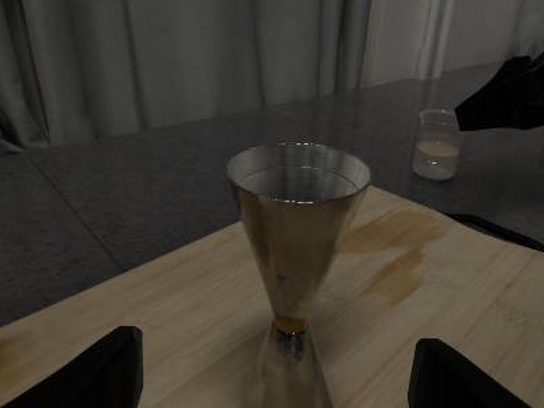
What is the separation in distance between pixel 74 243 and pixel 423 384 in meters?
0.30

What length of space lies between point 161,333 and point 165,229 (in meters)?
0.14

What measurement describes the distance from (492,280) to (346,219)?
19.1cm

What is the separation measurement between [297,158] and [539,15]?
1056 mm

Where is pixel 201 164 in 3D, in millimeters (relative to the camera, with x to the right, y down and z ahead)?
(-74, -41, 482)

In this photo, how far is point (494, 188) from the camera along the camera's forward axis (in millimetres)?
444

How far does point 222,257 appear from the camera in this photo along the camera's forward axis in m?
0.30

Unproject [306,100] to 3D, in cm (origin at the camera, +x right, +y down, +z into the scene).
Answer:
(5.3, -16.0, 70.8)

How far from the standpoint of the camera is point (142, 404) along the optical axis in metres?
0.20

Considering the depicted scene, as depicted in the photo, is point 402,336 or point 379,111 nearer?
point 402,336

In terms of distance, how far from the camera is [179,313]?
0.828 feet

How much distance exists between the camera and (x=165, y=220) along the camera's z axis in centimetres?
37.9

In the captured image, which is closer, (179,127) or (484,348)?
(484,348)

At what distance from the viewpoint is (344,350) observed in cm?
22.9

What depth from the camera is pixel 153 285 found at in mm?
273

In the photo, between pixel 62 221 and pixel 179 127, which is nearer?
pixel 62 221

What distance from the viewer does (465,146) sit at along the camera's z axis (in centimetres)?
54.6

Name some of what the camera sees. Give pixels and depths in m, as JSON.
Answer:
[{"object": "silver double jigger", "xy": [286, 217], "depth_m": 0.130}, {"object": "clear beaker", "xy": [432, 149], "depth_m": 0.442}]
